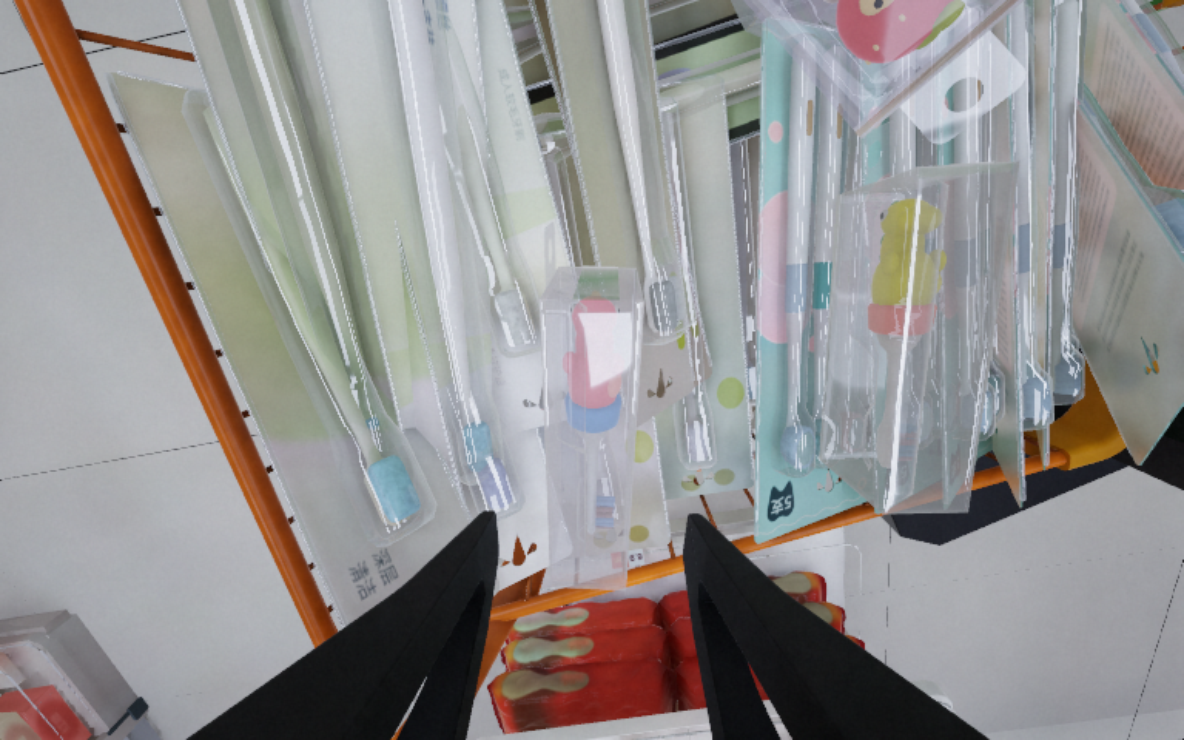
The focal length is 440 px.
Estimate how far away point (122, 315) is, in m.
0.97
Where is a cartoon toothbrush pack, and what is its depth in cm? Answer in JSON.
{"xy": [881, 444], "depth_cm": 16.2}
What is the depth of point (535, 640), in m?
1.06
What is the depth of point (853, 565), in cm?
120.6
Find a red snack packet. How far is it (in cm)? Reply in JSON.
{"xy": [554, 645], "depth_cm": 104.5}
